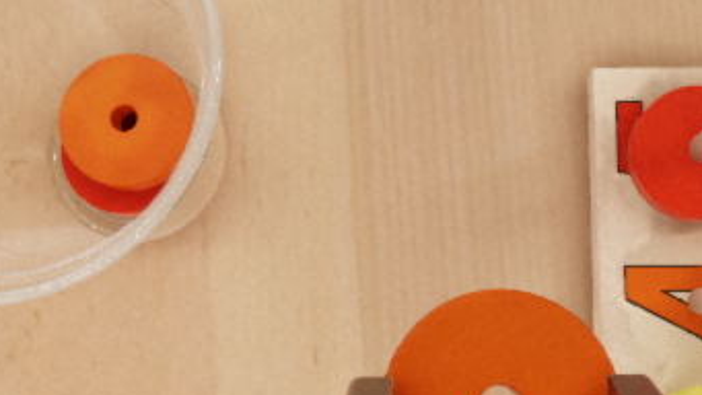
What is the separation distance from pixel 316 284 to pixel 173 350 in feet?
0.147

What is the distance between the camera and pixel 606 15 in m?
0.317

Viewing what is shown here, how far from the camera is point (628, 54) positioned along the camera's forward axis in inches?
12.41

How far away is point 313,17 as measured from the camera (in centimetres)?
32.5

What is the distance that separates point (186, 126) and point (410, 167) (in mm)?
66

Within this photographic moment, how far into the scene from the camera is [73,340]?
12.57 inches

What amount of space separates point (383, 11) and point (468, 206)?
6.4 centimetres

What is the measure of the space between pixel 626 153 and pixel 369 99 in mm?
76

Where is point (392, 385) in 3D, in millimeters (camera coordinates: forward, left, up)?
(166, -6, -29)

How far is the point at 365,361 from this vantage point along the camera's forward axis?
0.311 metres

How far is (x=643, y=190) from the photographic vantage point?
0.955ft

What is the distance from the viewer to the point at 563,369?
0.542 ft

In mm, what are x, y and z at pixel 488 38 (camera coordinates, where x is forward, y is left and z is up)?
(319, -41, 47)

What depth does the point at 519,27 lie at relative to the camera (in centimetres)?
31.9

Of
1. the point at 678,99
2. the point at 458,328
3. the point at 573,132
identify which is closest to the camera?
the point at 458,328

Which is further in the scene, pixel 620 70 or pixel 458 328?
pixel 620 70

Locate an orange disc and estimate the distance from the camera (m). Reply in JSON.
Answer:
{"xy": [120, 163], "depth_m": 0.298}
